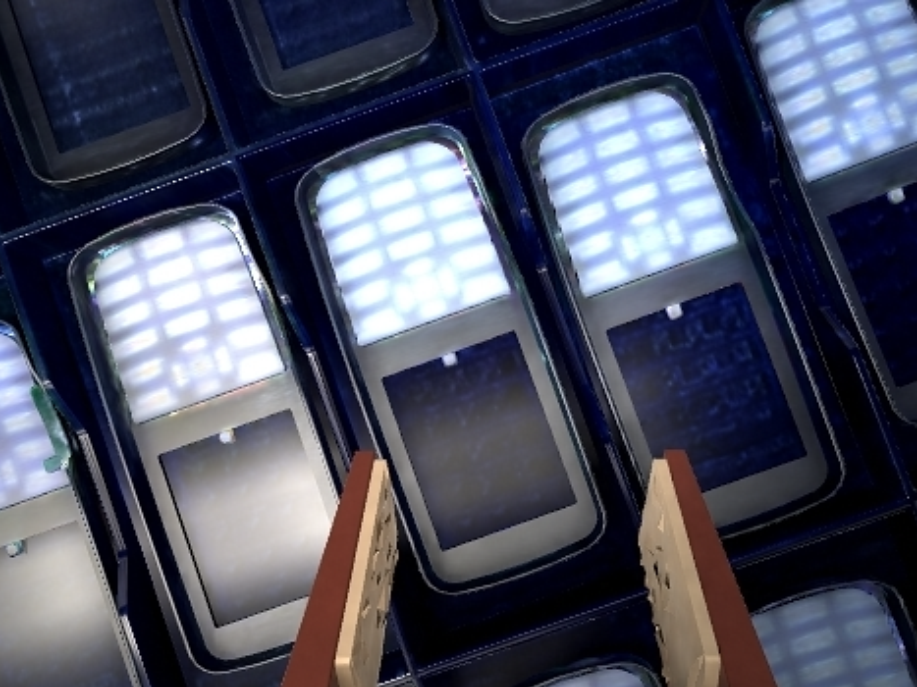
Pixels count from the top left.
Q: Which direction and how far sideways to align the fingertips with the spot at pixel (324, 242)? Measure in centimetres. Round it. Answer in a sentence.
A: With respect to the gripper tips, the lateral displacement of the spot at pixel (324, 242) is 5 cm to the left.
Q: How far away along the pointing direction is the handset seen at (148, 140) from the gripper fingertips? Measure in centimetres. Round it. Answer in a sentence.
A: The forward offset of the handset seen at (148, 140) from the gripper's fingertips along the approach axis is 10 cm.
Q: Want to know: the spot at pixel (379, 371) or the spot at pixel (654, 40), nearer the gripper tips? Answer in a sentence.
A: Weighing the spot at pixel (379, 371) against the spot at pixel (654, 40), the one closer to the hand is the spot at pixel (379, 371).
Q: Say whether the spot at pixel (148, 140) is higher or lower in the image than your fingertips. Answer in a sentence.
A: The spot at pixel (148, 140) is higher in the image.
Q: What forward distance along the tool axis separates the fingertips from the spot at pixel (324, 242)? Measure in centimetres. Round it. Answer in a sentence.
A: Counting only the direction the gripper points, the spot at pixel (324, 242) is ahead of the jaw tips by 9 cm.
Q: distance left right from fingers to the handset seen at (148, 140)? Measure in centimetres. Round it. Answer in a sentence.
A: Lining my fingers up with the handset seen at (148, 140) takes a sideways move of 10 cm to the left.
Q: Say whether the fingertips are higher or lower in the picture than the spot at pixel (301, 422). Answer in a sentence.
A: The fingertips are lower in the picture.
